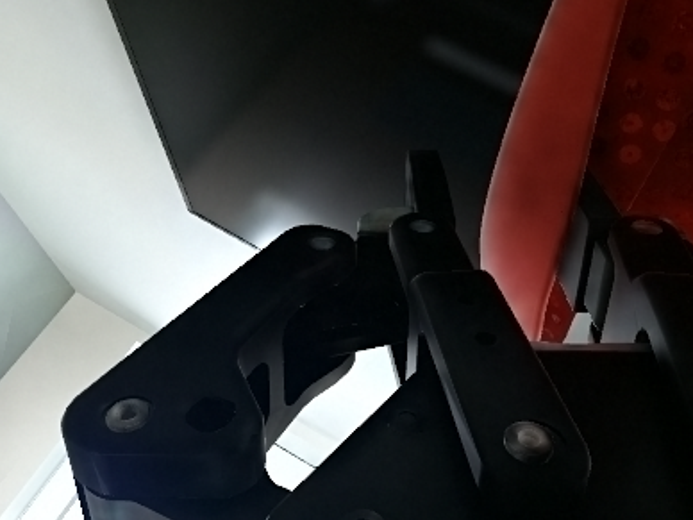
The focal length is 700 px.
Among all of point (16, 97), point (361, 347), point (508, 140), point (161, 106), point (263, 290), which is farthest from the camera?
point (16, 97)

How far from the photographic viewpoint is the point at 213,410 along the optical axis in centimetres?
8.8

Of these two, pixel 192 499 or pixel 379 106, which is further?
pixel 379 106

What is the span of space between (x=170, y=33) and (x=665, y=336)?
0.741 m

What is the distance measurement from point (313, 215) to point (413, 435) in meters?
0.838

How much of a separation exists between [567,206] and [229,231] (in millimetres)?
1031

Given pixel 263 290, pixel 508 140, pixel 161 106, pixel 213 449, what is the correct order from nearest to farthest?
pixel 213 449, pixel 263 290, pixel 508 140, pixel 161 106

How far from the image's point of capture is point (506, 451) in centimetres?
7.3

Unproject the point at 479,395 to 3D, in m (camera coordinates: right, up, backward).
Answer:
(0.015, -0.015, -0.080)

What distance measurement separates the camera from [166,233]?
6.563 feet

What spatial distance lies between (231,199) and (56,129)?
100.0cm

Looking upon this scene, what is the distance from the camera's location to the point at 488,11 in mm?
486

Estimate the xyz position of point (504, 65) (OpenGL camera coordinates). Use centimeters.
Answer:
(11.8, 14.6, -51.8)

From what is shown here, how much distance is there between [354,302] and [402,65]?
49.2cm

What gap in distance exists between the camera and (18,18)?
1421 millimetres

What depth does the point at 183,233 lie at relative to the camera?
1930 mm

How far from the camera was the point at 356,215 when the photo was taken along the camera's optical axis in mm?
848

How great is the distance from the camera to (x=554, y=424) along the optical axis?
0.250ft

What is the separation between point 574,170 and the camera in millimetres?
136

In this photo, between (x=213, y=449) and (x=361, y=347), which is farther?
(x=361, y=347)

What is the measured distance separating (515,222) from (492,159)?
472 millimetres

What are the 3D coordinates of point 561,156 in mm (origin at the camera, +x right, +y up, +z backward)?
(43, 21, -138)

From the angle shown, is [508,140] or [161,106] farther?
[161,106]
